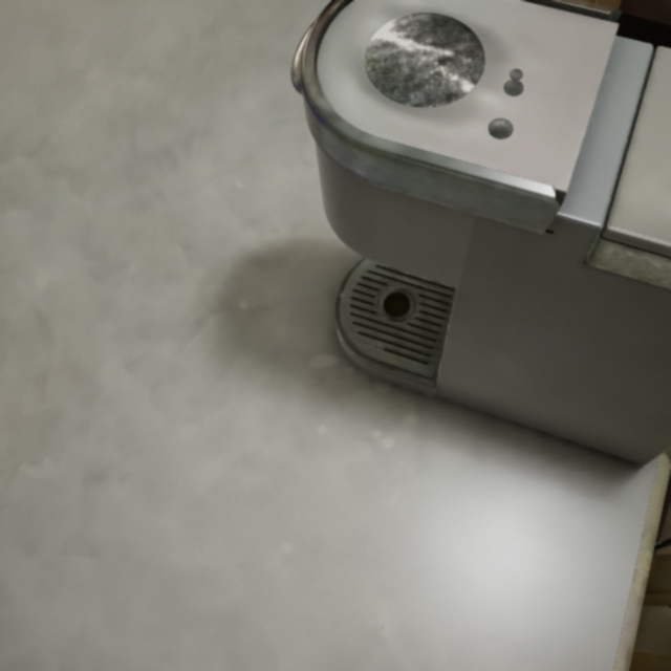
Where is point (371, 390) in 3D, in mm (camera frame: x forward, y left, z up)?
(613, -29, -44)

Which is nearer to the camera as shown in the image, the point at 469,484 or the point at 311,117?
the point at 311,117

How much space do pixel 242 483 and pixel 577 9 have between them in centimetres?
39.8

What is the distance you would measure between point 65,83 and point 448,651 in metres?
0.617

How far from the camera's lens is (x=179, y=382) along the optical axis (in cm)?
62.4

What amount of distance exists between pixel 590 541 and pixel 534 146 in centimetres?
34.1

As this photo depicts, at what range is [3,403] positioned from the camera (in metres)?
0.625

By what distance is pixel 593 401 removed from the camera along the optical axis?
1.642 feet

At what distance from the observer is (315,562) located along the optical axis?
56.5 cm

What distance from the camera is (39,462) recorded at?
604 mm

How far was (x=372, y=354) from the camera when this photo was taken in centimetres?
59.2

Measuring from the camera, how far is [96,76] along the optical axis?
0.750 meters

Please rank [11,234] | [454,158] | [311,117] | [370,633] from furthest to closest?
[11,234] → [370,633] → [311,117] → [454,158]

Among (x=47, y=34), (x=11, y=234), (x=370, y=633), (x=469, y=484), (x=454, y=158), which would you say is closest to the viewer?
(x=454, y=158)

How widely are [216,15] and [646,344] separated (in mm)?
567

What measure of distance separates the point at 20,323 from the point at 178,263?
142 mm

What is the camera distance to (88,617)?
55.8 centimetres

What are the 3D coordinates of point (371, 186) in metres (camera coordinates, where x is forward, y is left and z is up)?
(0.366, -0.017, 0.071)

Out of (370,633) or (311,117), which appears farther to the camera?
(370,633)

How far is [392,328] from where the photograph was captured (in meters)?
0.600

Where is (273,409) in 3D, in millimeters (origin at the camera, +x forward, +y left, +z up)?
(611, 50, -59)

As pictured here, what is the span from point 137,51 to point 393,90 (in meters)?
0.498

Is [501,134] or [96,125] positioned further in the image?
[96,125]
